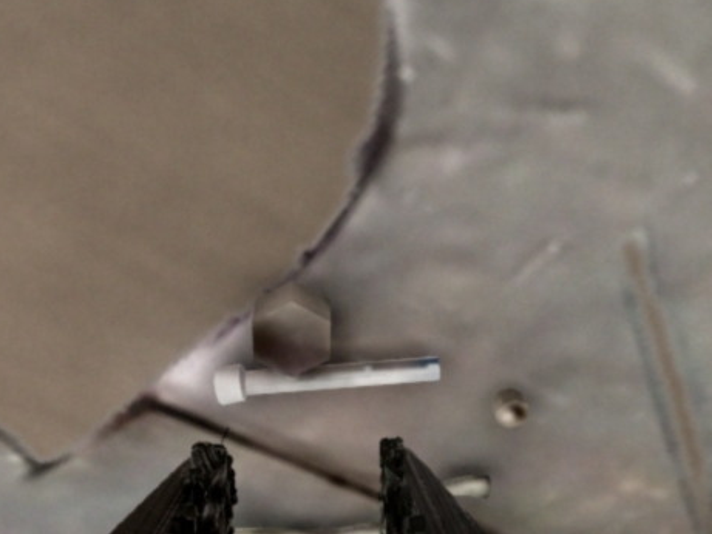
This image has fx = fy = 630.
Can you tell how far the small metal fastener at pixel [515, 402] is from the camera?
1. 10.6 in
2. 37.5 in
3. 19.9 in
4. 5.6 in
4.
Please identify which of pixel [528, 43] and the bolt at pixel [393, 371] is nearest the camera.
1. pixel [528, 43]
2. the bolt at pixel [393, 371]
1.
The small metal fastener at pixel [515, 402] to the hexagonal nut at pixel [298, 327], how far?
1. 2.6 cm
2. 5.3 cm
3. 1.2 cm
2.
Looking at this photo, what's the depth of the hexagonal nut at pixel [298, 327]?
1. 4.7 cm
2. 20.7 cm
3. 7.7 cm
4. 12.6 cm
4.
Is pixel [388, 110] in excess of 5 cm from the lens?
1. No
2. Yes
2.
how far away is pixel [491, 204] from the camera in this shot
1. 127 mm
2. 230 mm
1.
